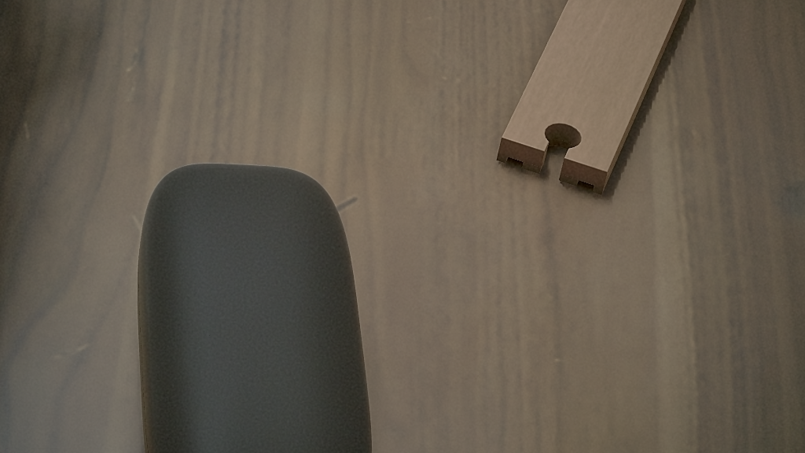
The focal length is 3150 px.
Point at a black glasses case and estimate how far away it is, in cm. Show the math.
Pixel: (209, 363)
Edge pixels: (137, 307), (357, 307)
Apparent size = 357 − 137 = 220 px
Physical size ≈ 6.8 cm
Depth = focal length × physical size ÷ apparent size = 3150 × 6.8 ÷ 220 = 97.4 cm
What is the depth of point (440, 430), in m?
0.998
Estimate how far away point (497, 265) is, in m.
1.059
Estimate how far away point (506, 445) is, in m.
0.997
